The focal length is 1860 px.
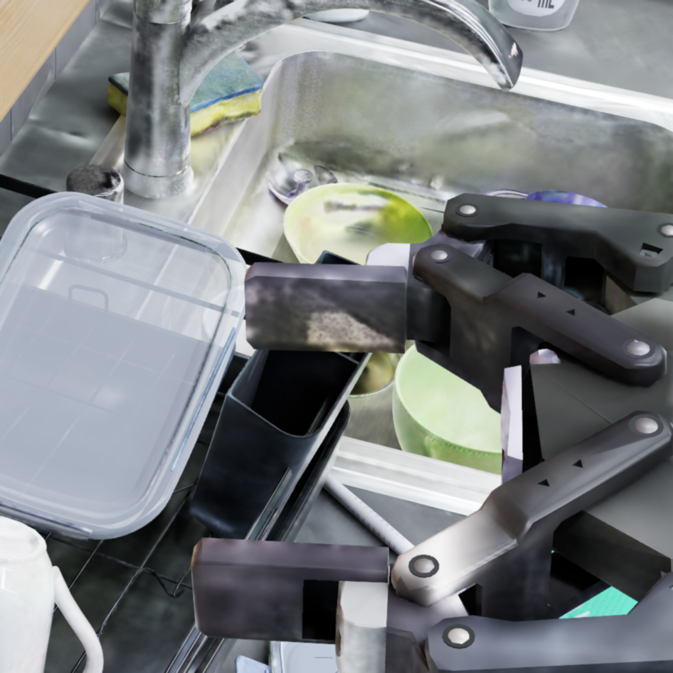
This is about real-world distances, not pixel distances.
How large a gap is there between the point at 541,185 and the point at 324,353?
24.38 inches

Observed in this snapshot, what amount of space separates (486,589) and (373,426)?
1091mm

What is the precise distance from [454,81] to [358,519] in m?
0.54

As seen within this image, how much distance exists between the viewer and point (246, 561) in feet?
1.16

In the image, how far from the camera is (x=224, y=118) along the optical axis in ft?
4.94

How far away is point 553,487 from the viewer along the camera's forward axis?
1.178 feet

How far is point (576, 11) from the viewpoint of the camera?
5.631 ft

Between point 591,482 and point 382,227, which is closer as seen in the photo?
point 591,482

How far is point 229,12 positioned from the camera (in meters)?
1.34

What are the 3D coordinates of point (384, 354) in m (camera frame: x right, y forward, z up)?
(0.039, 1.534, -0.015)

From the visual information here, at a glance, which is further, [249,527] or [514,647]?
[249,527]

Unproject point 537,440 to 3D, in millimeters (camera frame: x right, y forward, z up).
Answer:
(45, 411, -23)

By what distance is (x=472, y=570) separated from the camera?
349 mm

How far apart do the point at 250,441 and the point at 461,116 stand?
66.3 cm

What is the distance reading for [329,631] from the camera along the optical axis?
0.37 meters

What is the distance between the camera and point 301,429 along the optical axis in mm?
1117

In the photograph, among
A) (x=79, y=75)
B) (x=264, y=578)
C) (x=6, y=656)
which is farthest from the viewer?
(x=79, y=75)
